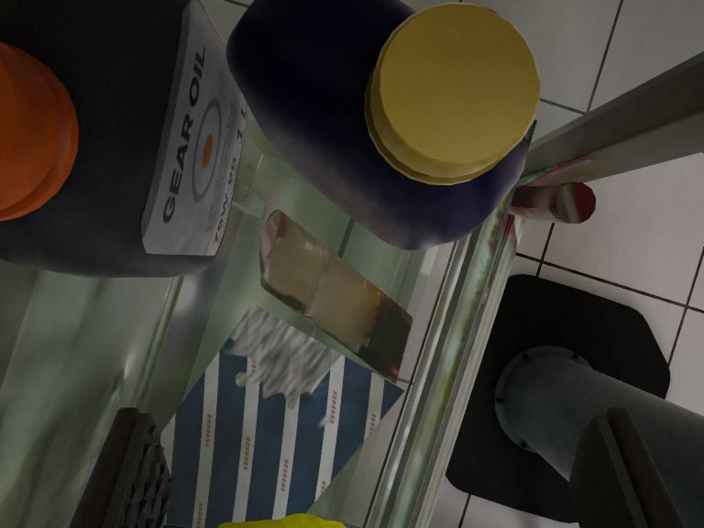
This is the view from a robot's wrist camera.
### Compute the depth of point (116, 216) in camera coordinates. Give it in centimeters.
19.9

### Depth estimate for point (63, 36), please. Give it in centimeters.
17.7

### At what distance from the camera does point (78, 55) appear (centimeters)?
17.7

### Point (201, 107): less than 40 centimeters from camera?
yes

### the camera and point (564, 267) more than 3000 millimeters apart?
no

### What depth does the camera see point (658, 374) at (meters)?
1.248

